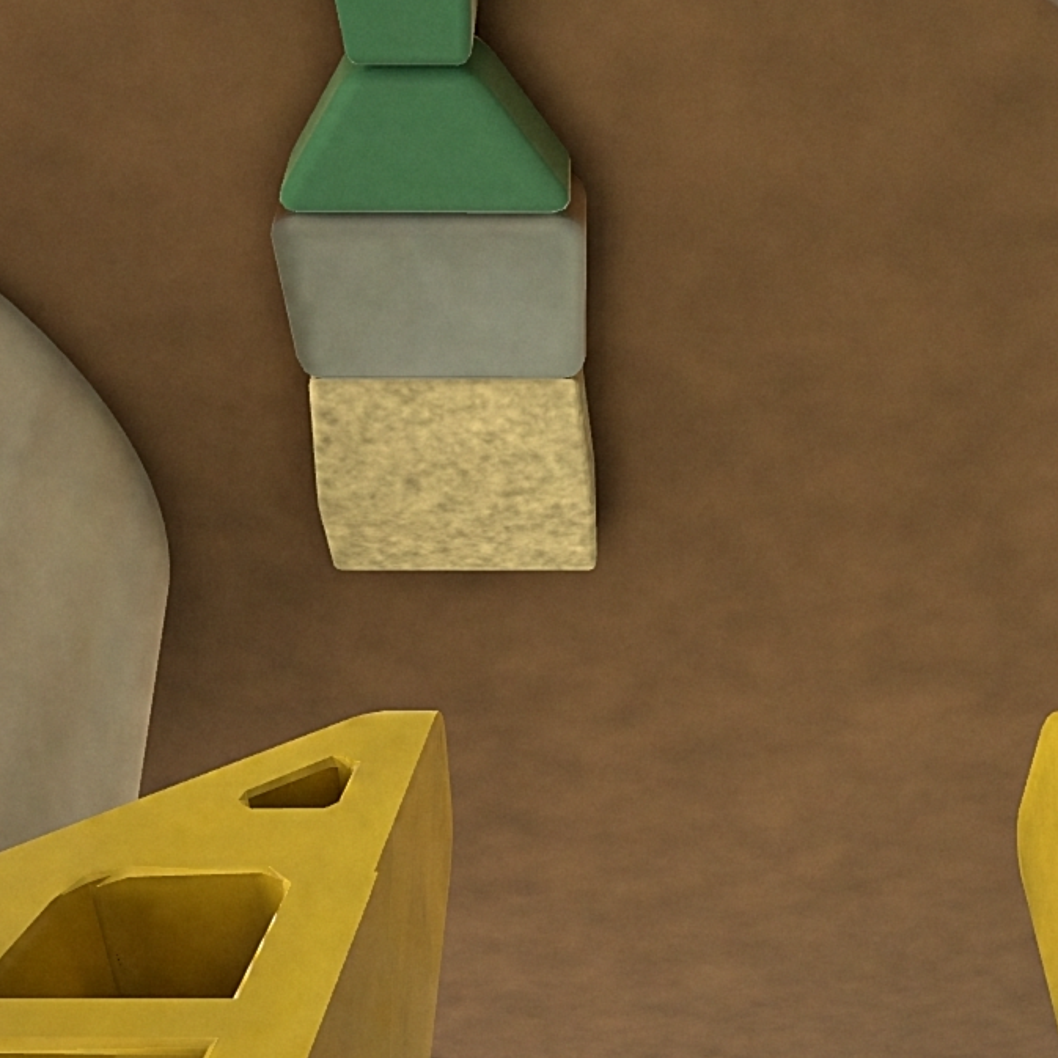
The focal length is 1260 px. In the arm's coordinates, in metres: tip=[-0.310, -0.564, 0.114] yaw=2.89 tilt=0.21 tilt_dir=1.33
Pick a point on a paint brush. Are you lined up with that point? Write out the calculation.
Paint brush: at (434, 370)
Where the gripper would land: (669, 64)
Gap right in the picture ≈ -0.031 m
Gap up in the picture ≈ -0.039 m
Picture right, in the arm's axes = (cos(yaw), sin(yaw)) = (cos(2.89), sin(2.89)) = (-0.969, 0.249)
Picture up, in the arm's axes = (-sin(yaw), cos(yaw)) = (-0.249, -0.969)
Move = gap right × picture right + gap up × picture up = -0.031 × (-0.969, 0.249) + (-0.039) × (-0.249, -0.969) = (0.040, 0.030) m
Goal = tip + move = (-0.310, -0.564) + (0.040, 0.030) = (-0.270, -0.534) m
Length of the move = √(0.040² + 0.030²) = 0.050 m
Lined up (within 0.02 m)? 0.050 ≥ 0.02, so no
